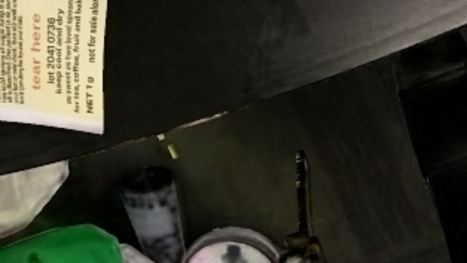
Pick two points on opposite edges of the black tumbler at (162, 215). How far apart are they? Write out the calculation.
True size ≈ 7.1 cm
Edge pixels: (133, 225), (178, 211)
Size in the image = √((178 - 133)² + (225 - 211)²) = 47 px
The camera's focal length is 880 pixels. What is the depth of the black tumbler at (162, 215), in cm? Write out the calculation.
Depth = focal length × true size / size in the image = 880 × 7.1 / 47 = 132.9 cm
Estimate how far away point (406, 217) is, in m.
1.430
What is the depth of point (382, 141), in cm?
137.9
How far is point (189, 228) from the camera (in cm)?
143.8
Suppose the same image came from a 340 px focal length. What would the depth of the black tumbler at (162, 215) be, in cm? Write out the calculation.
Depth = focal length × true size / size in the image = 340 × 7.1 / 47 = 51.4 cm
